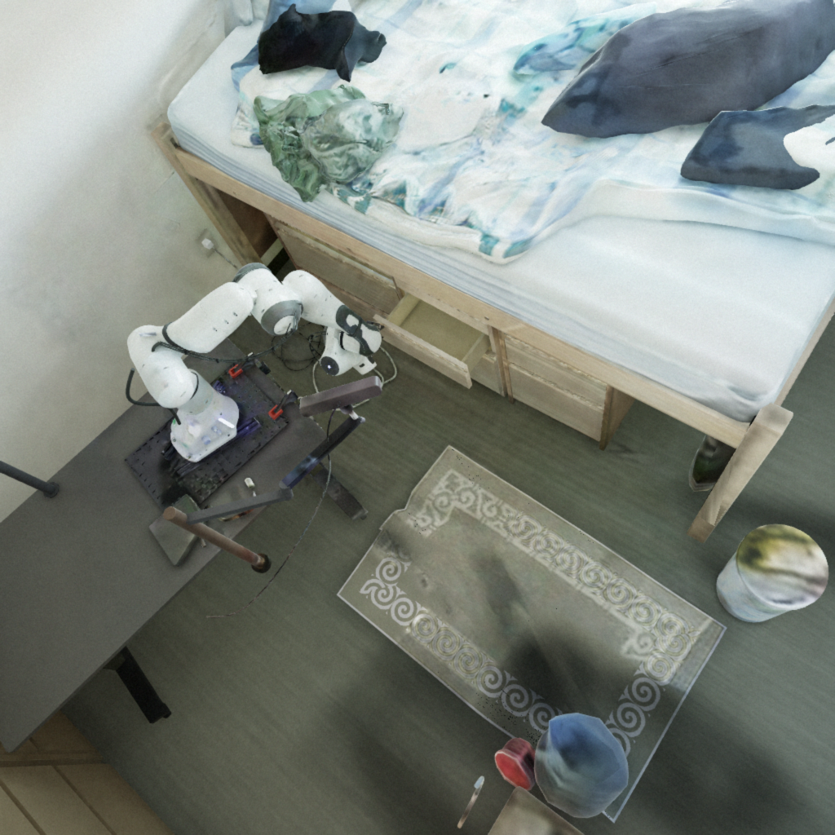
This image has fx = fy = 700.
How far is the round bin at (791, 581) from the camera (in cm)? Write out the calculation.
Physical span ~ 24.7 cm
Edge pixels: (755, 529), (784, 613)
Span in pixels = sqrt((784 - 755)**2 + (613 - 529)**2) = 89 px
Depth = focal length * physical span / span in pixels = 700 * 24.7 / 89 = 194.3 cm
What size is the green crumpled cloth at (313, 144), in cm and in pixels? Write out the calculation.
Physical span ~ 40.4 cm
Edge pixels: (266, 151), (399, 133)
Span in pixels = sqrt((399 - 266)**2 + (151 - 133)**2) = 134 px
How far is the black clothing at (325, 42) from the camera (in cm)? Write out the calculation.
Physical span ~ 37.3 cm
Edge pixels: (260, 36), (382, 48)
Span in pixels = sqrt((382 - 260)**2 + (48 - 36)**2) = 123 px
Depth = focal length * physical span / span in pixels = 700 * 37.3 / 123 = 212.3 cm
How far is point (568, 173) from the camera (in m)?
1.802
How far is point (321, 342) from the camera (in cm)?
306.3
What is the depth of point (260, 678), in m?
2.505
